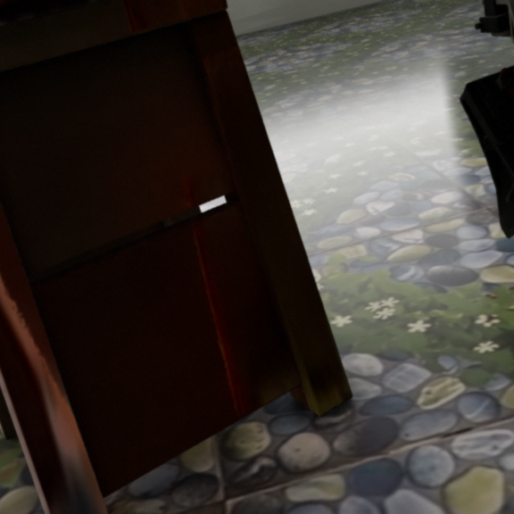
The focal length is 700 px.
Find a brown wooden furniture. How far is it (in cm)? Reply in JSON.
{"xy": [74, 348], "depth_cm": 48.1}
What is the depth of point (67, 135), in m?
0.45
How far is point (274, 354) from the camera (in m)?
0.57
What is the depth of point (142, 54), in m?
0.47
